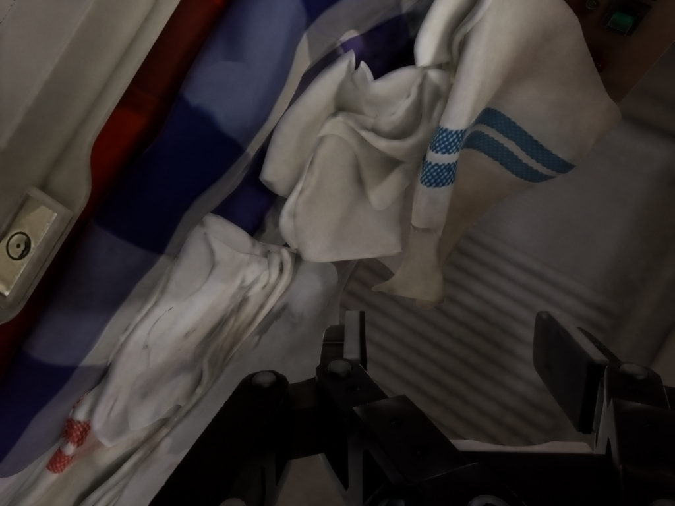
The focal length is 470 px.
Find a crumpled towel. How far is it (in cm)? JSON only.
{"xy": [370, 151], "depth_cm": 23.7}
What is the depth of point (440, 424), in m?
0.341
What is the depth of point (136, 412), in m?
0.181
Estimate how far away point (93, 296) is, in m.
0.146
